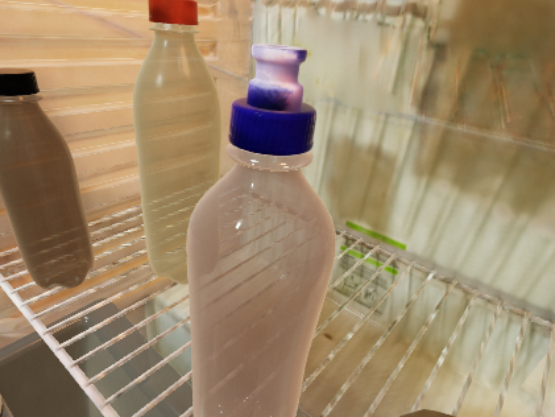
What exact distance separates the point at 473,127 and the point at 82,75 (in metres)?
0.390

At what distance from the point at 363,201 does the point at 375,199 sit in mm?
16

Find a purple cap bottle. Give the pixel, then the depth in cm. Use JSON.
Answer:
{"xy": [277, 214], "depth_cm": 11.4}

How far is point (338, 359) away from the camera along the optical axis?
44.9 cm

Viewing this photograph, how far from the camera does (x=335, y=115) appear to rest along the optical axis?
45.8 centimetres

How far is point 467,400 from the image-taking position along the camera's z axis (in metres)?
0.414

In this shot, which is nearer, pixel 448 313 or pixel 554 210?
pixel 554 210

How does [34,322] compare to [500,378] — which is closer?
[34,322]

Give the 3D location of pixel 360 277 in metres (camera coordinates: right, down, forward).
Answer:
(0.114, 0.103, 0.501)

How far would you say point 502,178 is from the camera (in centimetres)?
37.2

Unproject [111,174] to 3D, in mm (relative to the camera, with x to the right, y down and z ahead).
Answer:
(-203, -37, 421)

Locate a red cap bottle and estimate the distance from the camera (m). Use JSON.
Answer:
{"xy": [183, 129], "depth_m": 0.249}

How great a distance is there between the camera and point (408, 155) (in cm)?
41.9

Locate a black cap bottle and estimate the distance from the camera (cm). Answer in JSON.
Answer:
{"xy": [63, 246], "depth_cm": 27.1}

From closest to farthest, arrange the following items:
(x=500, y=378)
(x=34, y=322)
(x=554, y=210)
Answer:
(x=34, y=322) → (x=554, y=210) → (x=500, y=378)

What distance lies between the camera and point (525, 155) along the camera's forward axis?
0.357m

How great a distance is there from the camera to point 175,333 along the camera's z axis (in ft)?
1.686

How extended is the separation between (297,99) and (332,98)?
1.186ft

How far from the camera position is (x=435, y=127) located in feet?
1.297

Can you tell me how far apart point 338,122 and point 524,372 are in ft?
1.190
